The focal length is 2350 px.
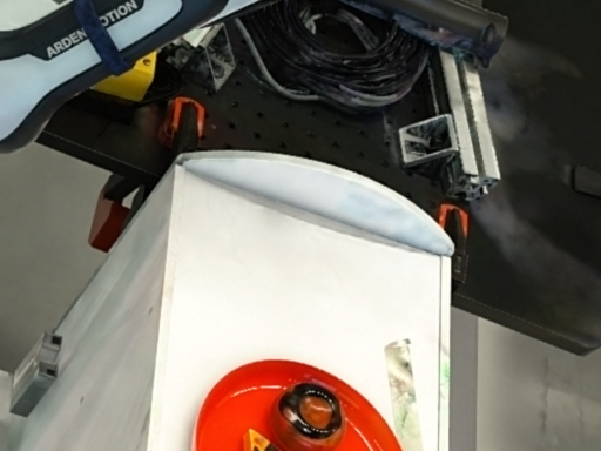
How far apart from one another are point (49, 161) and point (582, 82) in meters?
0.827

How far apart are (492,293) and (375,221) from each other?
0.231 metres

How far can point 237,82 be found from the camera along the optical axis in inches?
83.39

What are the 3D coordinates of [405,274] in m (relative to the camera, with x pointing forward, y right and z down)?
(1.946, 0.087, 0.040)

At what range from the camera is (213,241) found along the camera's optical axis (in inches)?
73.65

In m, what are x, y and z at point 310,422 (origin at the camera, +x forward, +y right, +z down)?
(1.780, 0.008, 0.149)

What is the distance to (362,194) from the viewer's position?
1.917 meters

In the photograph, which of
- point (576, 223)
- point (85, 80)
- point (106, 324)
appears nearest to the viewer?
point (85, 80)

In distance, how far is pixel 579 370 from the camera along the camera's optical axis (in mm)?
3138

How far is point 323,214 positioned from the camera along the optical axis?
6.365 feet

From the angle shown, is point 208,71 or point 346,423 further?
point 208,71

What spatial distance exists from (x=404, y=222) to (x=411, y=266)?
0.125 ft

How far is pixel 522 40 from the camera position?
2.343m

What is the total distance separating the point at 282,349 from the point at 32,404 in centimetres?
31.6

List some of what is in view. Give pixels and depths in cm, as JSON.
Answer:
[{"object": "white cabinet", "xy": [350, 189], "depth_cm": 191.2}]

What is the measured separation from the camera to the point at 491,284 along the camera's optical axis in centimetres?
214.0

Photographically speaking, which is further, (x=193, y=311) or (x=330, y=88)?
(x=330, y=88)

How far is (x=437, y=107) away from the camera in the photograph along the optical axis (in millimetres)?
2193
